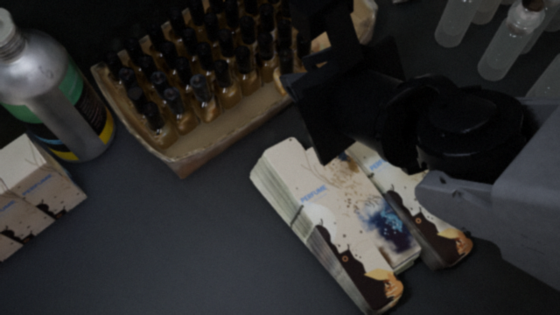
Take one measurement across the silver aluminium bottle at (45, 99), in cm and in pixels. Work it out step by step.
Actual size ≈ 7.0 cm
Edge pixels: (22, 124), (78, 67)
Apparent size = √((78 - 22)² + (124 - 67)²) = 80 px
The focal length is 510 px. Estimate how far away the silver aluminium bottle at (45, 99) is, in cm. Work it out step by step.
Depth = focal length · actual size / apparent size = 510 · 7.0 / 80 = 44.6 cm
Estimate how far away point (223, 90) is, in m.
0.516
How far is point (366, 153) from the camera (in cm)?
49.7
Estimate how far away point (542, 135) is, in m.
0.269
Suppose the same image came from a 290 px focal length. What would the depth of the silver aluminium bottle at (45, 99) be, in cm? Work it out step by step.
Depth = focal length · actual size / apparent size = 290 · 7.0 / 80 = 25.4 cm
